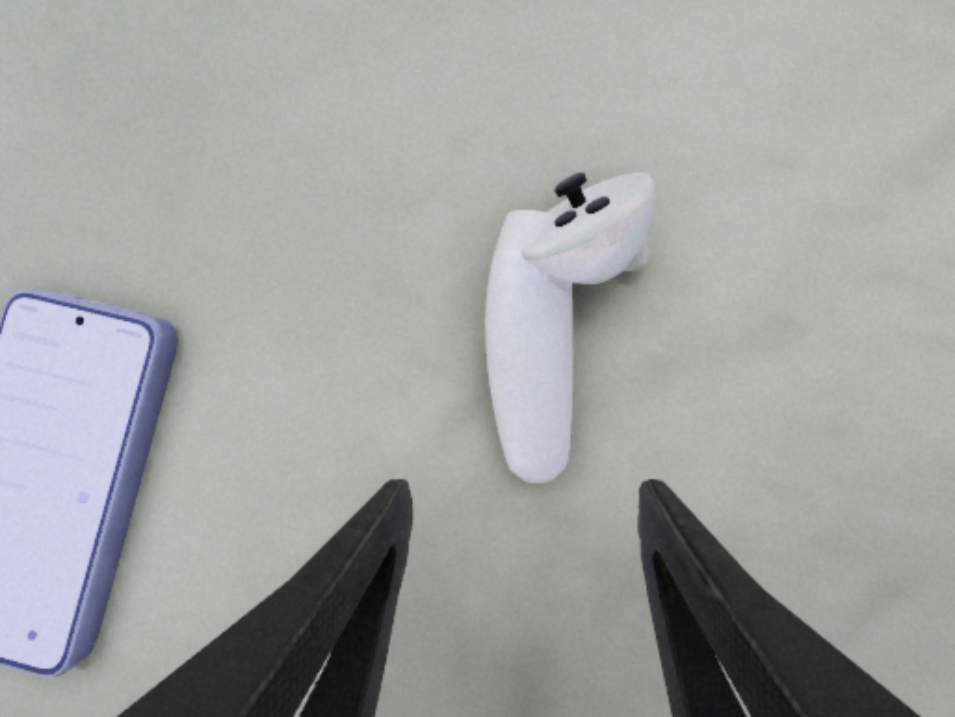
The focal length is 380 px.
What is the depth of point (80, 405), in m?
0.169
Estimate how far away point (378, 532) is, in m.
0.078
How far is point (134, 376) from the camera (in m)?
0.169
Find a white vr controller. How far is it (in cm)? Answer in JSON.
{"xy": [528, 316], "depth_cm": 13.9}
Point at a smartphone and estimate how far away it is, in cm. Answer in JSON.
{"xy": [39, 567], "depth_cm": 16.6}
